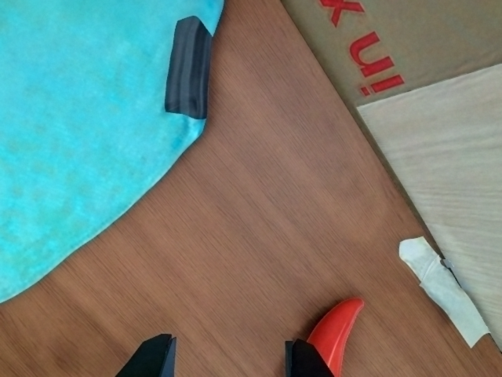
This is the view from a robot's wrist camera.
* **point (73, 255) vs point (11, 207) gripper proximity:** point (73, 255)
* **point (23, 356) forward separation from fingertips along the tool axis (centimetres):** 4
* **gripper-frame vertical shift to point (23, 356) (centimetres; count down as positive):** 3
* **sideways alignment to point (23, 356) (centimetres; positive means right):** -11
